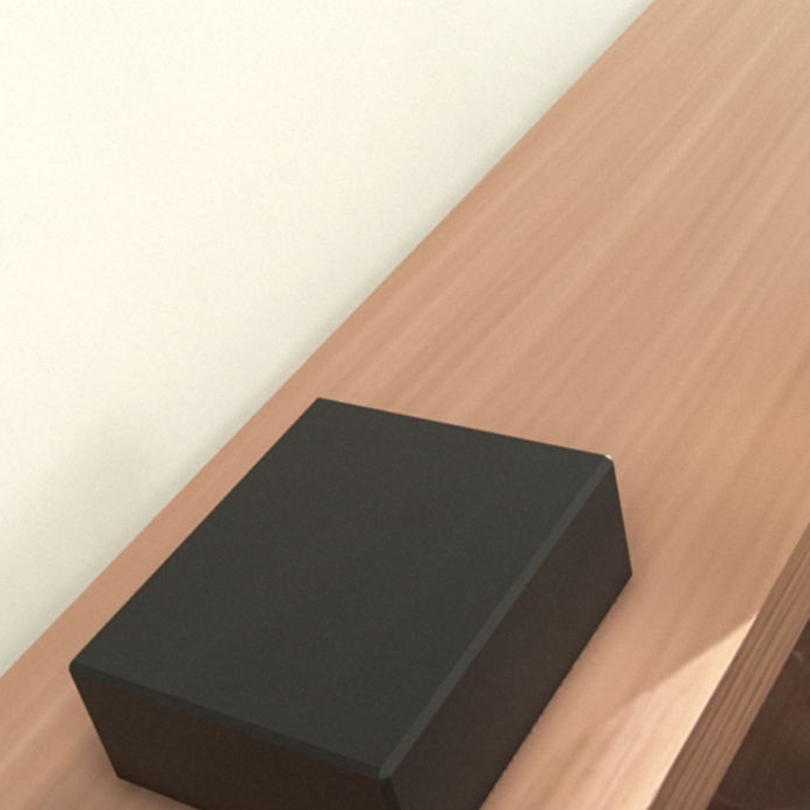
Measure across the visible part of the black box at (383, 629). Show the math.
Real span ~ 10.7 cm
Endpoints: (207, 514), (532, 727)
Span in pixels = sqrt((532 - 207)**2 + (727 - 514)**2) = 389 px
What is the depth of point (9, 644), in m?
0.503
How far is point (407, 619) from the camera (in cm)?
40.1
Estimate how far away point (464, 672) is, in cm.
38.5
